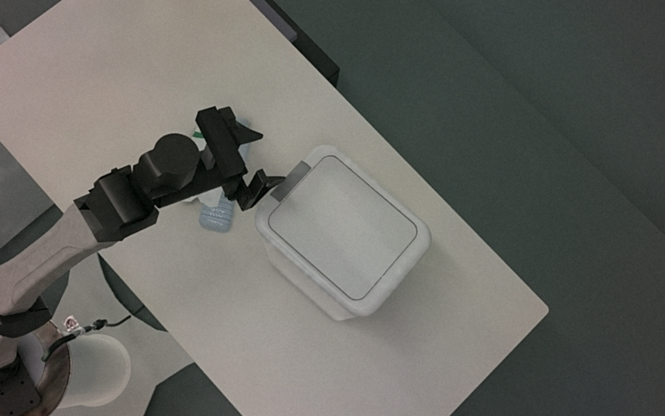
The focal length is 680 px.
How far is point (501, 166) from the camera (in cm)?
227.7
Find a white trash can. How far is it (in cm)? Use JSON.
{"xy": [332, 242], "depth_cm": 105.2}
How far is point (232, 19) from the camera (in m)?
1.506
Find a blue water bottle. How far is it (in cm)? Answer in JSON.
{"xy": [224, 216], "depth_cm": 134.6}
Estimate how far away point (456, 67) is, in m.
2.349
